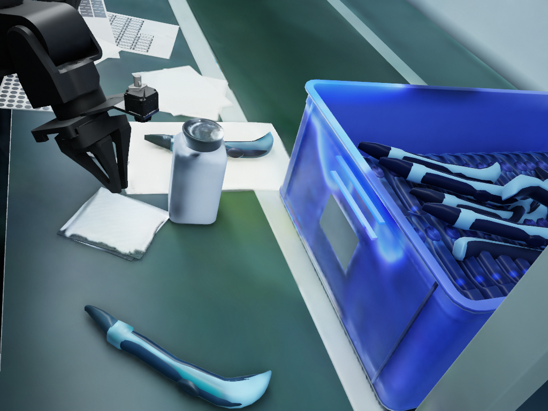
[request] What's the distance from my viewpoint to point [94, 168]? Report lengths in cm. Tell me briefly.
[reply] Close to 58.3 cm.
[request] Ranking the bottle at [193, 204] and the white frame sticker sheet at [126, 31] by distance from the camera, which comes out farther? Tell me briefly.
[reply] The white frame sticker sheet is further away.
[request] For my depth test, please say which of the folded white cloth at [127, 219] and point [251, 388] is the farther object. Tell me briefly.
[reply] The more distant is the folded white cloth at [127, 219].
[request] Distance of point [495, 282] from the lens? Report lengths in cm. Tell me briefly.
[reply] Looks like 54.8 cm.
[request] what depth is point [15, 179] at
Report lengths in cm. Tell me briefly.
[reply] It's roughly 63.7 cm from the lens.
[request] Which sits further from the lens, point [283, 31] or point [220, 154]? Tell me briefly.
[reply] Point [283, 31], it's more distant.
